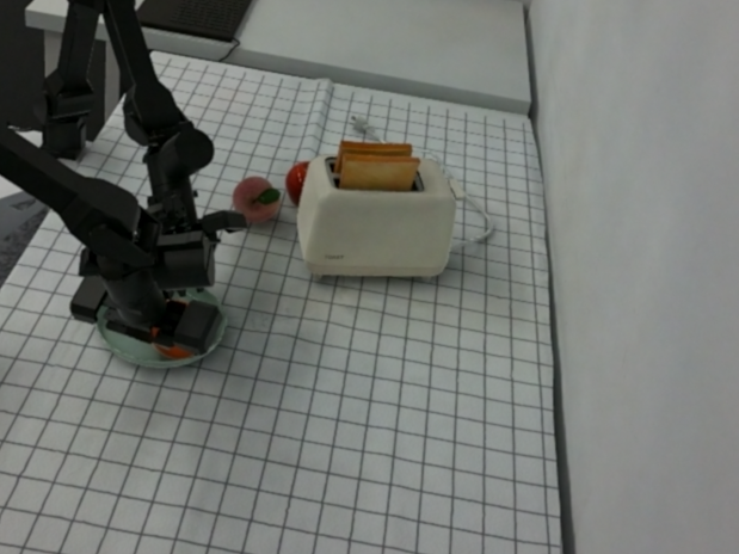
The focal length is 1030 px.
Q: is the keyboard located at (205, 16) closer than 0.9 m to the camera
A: Nope
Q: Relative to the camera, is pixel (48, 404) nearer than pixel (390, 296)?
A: Yep
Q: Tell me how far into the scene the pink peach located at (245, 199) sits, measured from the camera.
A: Roughly 1.64 m
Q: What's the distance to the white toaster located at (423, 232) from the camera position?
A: Roughly 1.55 m
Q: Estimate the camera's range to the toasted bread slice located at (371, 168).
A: Roughly 1.50 m
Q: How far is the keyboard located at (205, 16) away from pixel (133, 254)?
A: Roughly 1.19 m
